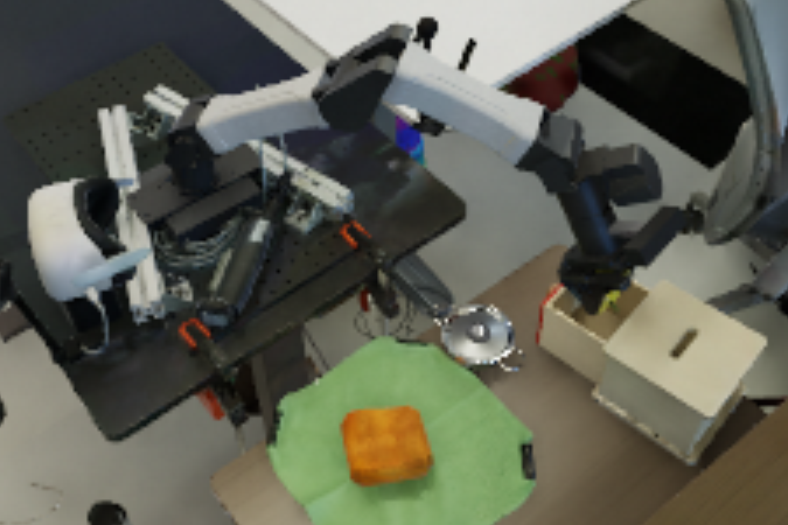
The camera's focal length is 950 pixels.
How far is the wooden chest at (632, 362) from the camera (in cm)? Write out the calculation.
Physical size ≈ 18.1 cm
Edge pixels: (604, 405), (681, 290)
Size in pixels = √((681 - 604)² + (405 - 290)²) = 138 px
Depth = focal length × physical size / size in pixels = 950 × 18.1 / 138 = 124.6 cm
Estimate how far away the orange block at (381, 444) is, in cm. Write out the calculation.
Physical size ≈ 10.4 cm
Edge pixels: (343, 451), (426, 437)
Size in pixels = √((426 - 343)² + (451 - 437)²) = 84 px
Depth = focal length × physical size / size in pixels = 950 × 10.4 / 84 = 117.6 cm
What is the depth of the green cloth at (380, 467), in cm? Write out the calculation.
Physical size ≈ 29.0 cm
Edge pixels: (311, 517), (489, 390)
Size in pixels = √((489 - 311)² + (517 - 390)²) = 219 px
Depth = focal length × physical size / size in pixels = 950 × 29.0 / 219 = 125.8 cm
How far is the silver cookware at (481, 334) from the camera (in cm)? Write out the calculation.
Physical size ≈ 9.8 cm
Edge pixels: (442, 334), (513, 334)
Size in pixels = 513 - 442 = 71 px
Depth = focal length × physical size / size in pixels = 950 × 9.8 / 71 = 131.1 cm
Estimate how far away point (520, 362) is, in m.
1.309
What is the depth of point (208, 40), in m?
1.717
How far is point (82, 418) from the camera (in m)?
2.058
